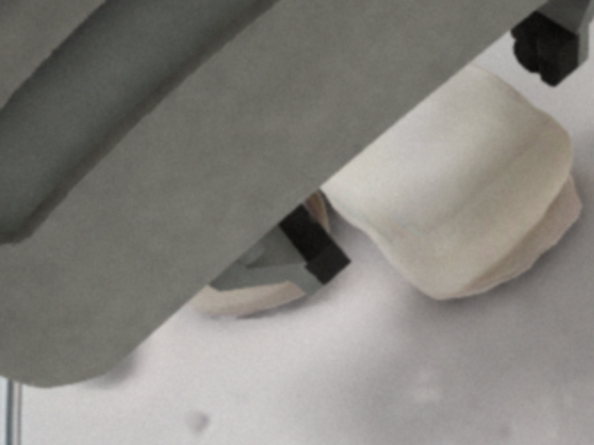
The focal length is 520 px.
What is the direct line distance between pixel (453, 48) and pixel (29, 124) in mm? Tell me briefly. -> The direct distance between pixel (453, 48) and pixel (29, 124) works out to 68 millimetres.
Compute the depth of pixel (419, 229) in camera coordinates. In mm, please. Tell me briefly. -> The range from the camera to pixel (419, 229) is 140 millimetres.
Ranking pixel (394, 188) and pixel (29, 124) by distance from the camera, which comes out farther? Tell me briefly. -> From the camera's viewpoint, the farther of pixel (394, 188) and pixel (29, 124) is pixel (394, 188).
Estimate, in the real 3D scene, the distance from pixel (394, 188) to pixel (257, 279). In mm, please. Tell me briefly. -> In the real scene, pixel (394, 188) and pixel (257, 279) are separated by 51 millimetres, point to point.
